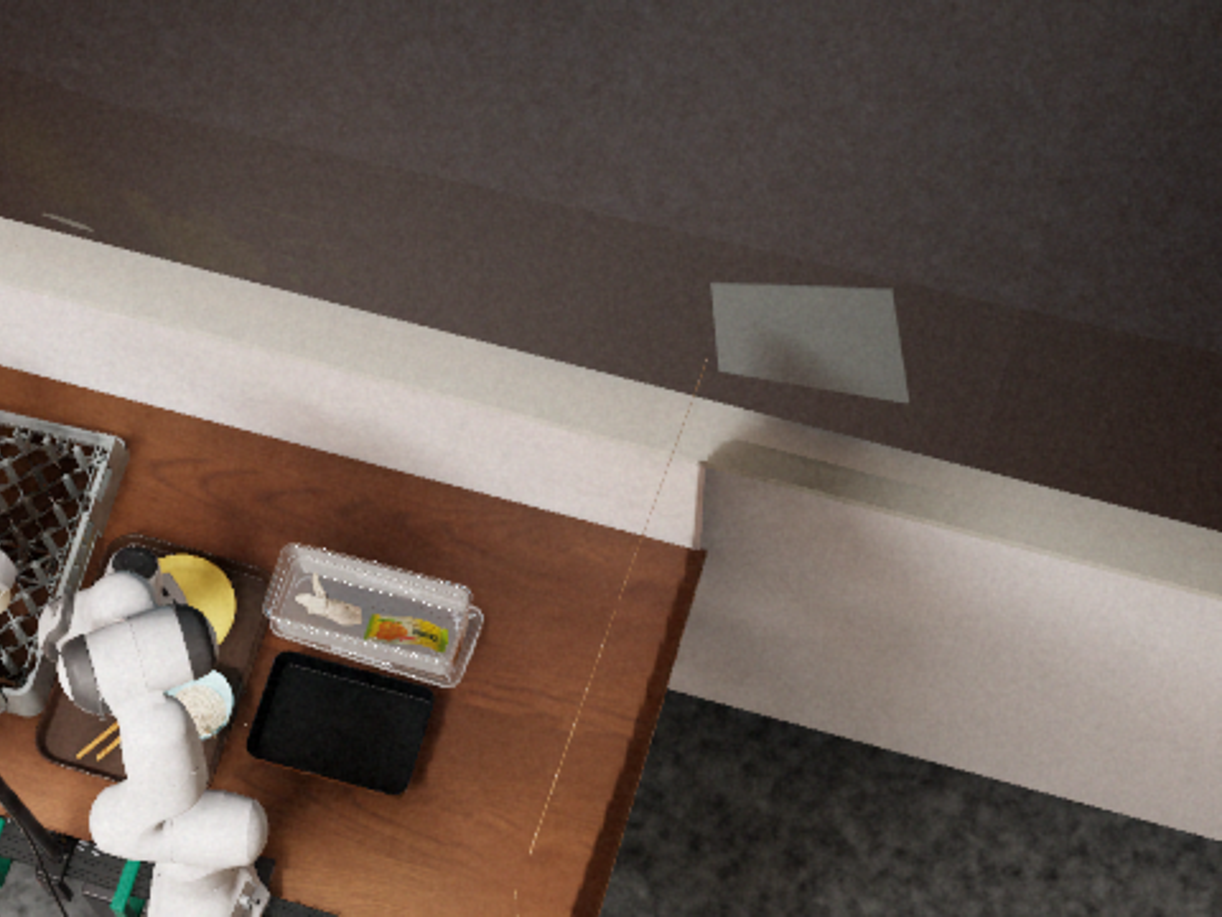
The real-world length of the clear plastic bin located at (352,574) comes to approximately 0.33 m.
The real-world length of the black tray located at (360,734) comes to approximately 0.26 m.
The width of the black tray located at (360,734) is 0.18 m.
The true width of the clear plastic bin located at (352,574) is 0.15 m.
